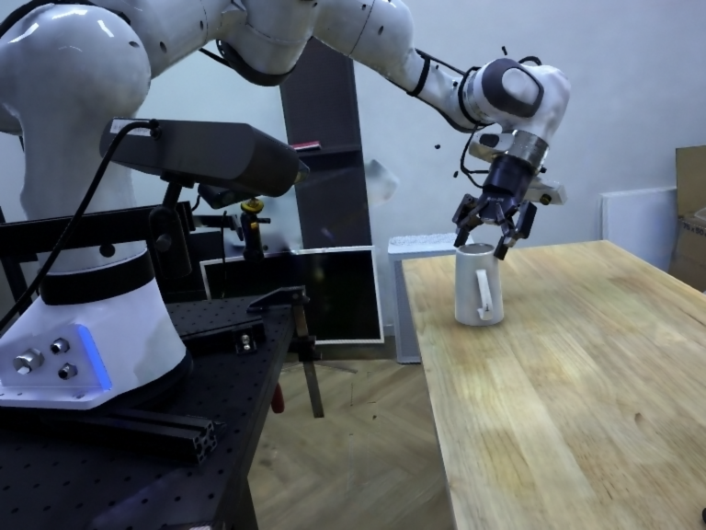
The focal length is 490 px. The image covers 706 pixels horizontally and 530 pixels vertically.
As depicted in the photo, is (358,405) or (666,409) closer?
(666,409)

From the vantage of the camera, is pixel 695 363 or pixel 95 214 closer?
pixel 95 214

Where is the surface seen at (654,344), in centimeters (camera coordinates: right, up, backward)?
(44.5, -11.8, -71.9)

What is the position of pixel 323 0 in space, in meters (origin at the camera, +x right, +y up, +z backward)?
(-0.042, 0.370, -0.681)

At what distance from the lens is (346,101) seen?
79.72 inches

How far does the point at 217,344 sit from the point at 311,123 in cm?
154.1

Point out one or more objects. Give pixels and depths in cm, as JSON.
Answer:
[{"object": "mug", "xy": [484, 288], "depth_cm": 79.5}]

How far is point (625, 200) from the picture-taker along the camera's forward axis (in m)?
2.063

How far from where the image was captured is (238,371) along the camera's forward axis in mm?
635

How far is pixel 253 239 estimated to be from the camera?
28.41 inches

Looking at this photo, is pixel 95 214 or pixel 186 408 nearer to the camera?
pixel 95 214

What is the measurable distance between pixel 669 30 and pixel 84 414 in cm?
232.9

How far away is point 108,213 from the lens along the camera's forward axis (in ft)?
1.011

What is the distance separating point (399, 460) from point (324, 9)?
129.4 centimetres

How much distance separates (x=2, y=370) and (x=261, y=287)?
1502mm

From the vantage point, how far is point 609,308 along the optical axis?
84.8cm

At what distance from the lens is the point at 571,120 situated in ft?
6.648

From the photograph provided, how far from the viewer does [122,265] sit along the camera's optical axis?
0.527 metres
